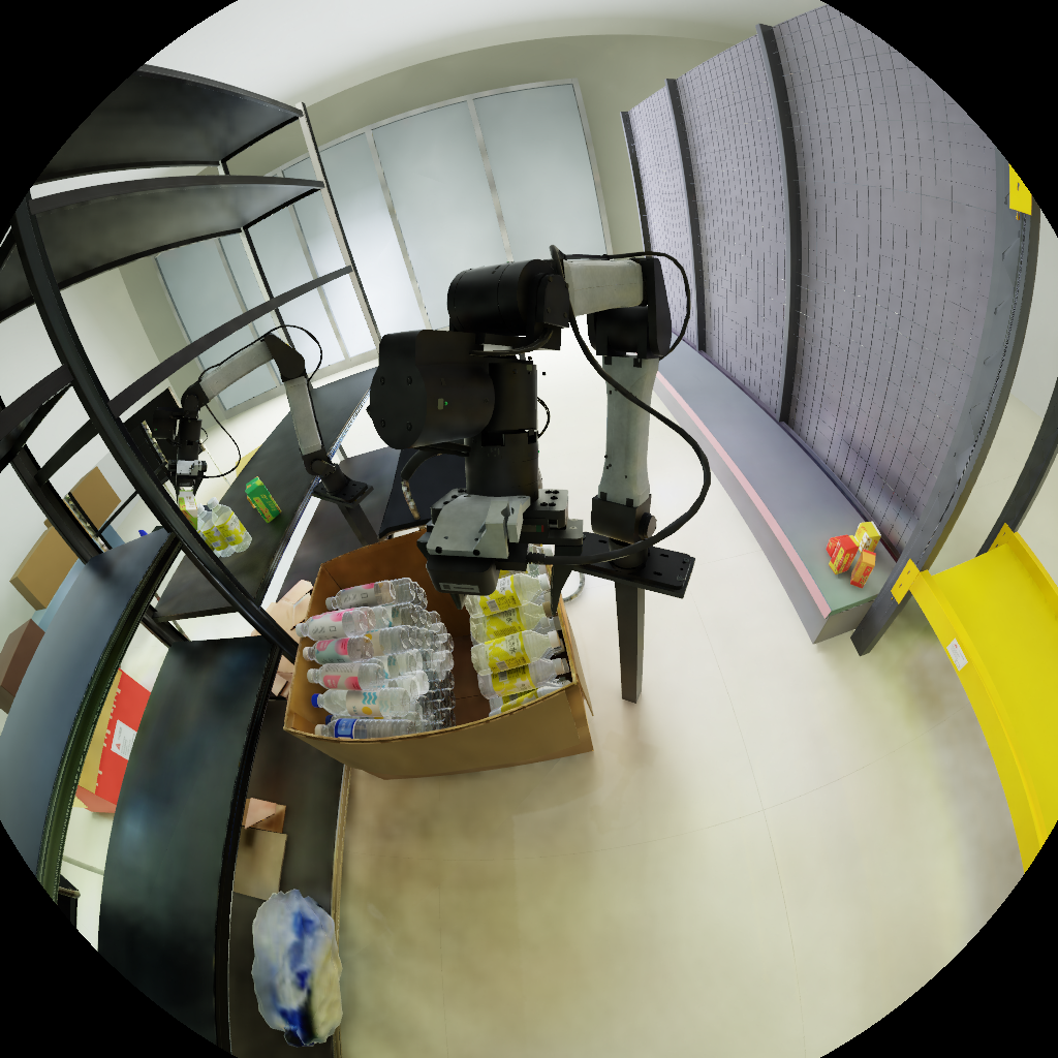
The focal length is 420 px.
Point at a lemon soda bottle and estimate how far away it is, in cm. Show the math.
Location: (534, 649)
Edge pixels: (472, 662), (549, 640)
Apparent span = sqrt((549 - 472)**2 + (662 - 640)**2) = 80 px
Actual span ~ 15.1 cm
Distance from the camera = focal length * actual span / apparent span = 420 * 15.1 / 80 = 79.3 cm
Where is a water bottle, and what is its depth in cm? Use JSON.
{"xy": [380, 707], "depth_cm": 74.2}
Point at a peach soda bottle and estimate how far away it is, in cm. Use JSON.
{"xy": [356, 652], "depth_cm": 78.3}
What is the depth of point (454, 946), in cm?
61.2
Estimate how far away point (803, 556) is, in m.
1.025
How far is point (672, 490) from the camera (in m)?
1.604
